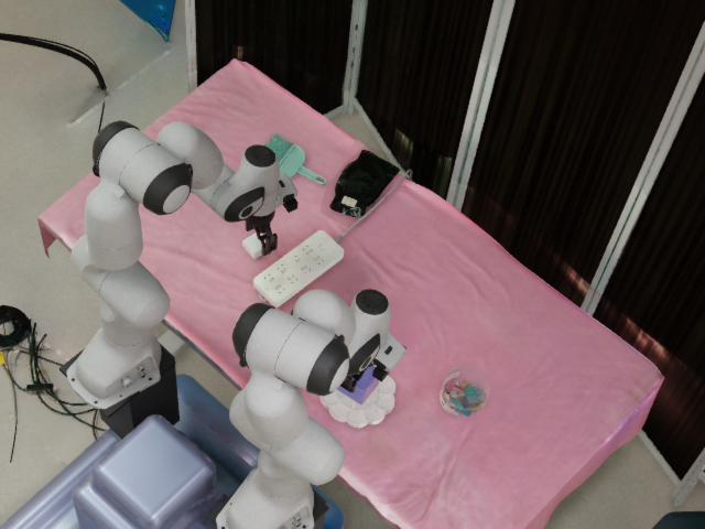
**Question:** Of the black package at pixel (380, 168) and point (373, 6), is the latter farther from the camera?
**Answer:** yes

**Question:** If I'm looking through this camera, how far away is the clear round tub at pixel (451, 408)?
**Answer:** 3.03 m

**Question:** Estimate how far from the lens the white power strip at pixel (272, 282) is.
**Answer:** 3.17 m

